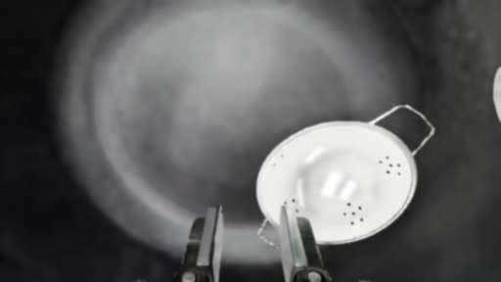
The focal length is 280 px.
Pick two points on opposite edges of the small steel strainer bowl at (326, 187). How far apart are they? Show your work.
True size ≈ 9.7 cm
Opposite edges: (258, 201), (415, 163)
Apparent size = √((415 − 258)² + (201 − 163)²) = 162 px
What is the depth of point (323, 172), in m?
0.214
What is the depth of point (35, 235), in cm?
16.3
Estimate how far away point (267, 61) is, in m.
0.179
